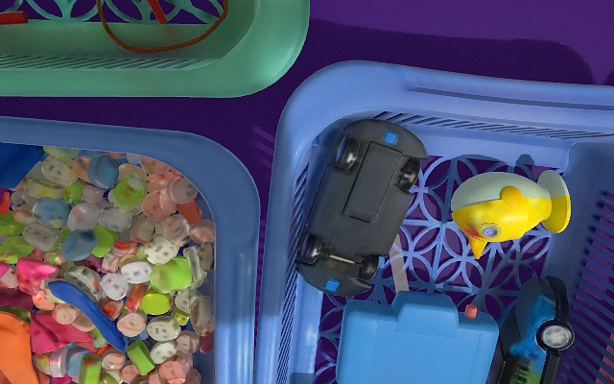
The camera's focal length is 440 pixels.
1. Is the rubber band at (213, 27) in front of the blue basket at (548, 114), as seen from the camera?
[1] Yes
[2] No
[2] No
2. I want to know how far the rubber band at (213, 27) is from the surface at (474, 244).
[1] 6.5 centimetres
[2] 11.9 centimetres
[2] 11.9 centimetres
3. What's the depth to the surface at (406, 76)?
[1] 7.8 centimetres
[2] 11.9 centimetres
[2] 11.9 centimetres
4. is the camera less than 40 centimetres away from the eraser at (115, 292)
[1] No
[2] Yes
[2] Yes
